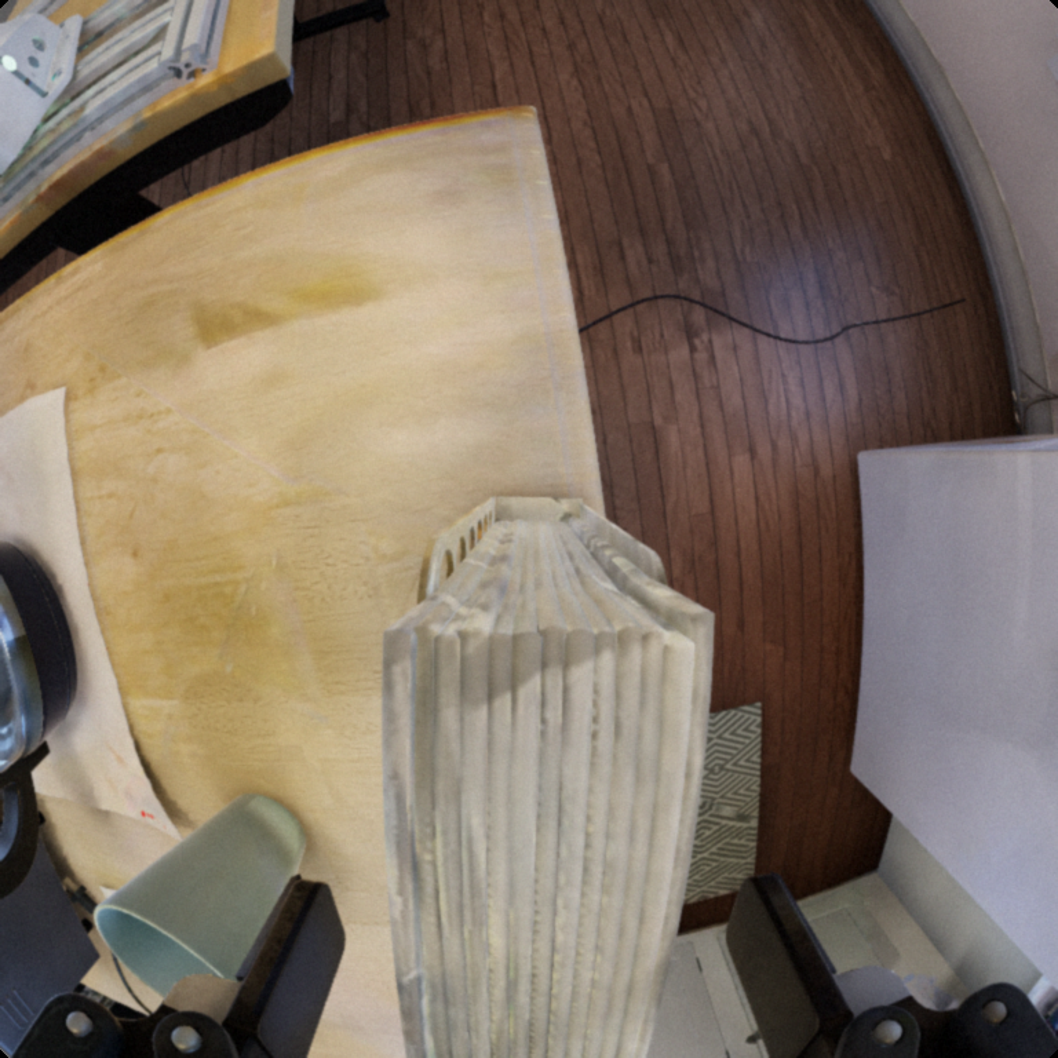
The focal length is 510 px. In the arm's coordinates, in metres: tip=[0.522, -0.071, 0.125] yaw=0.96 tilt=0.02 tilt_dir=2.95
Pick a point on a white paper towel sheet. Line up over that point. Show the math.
White paper towel sheet: pixel (84, 772)
Where the gripper would land: (534, 654)
Offset right in the picture ~ -0.337 m
Offset up in the picture ~ -0.125 m
Picture right, in the arm's axes = (cos(yaw), sin(yaw)) = (cos(0.96), sin(0.96)) = (0.574, 0.819)
Picture up, in the arm's axes = (-sin(yaw), cos(yaw)) = (-0.819, 0.574)
Move = offset right * picture right + offset up * picture up = -0.337 * (0.574, 0.819) + (-0.125) * (-0.819, 0.574) = (-0.091, -0.348) m
New position = tip + move = (0.522, -0.071) + (-0.091, -0.348) = (0.431, -0.419) m
Length of the move = sqrt((-0.091)**2 + (-0.348)**2) = 0.360 m
Lined up before the move (within 0.02 m)? 0.360 >= 0.02, so no
